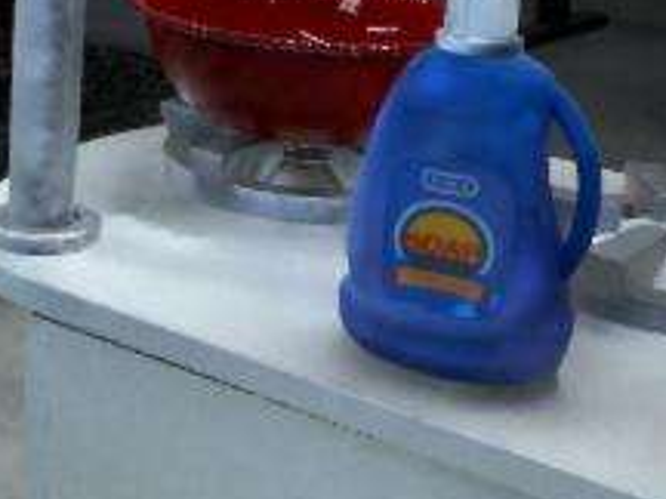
Operator: Depth of the blue bottle at pixel [445, 269] from the viewer in inches?
Robot: about 16 inches
Operator: From the viewpoint of this shot, is the surface at [127, 392] under 37 inches away?
Robot: yes
Operator: So which is further, the surface at [97, 229] or the surface at [439, 454]?
Robot: the surface at [97, 229]
Operator: The surface at [78, 324] is it farther from camera than the surface at [7, 371]?
Robot: no
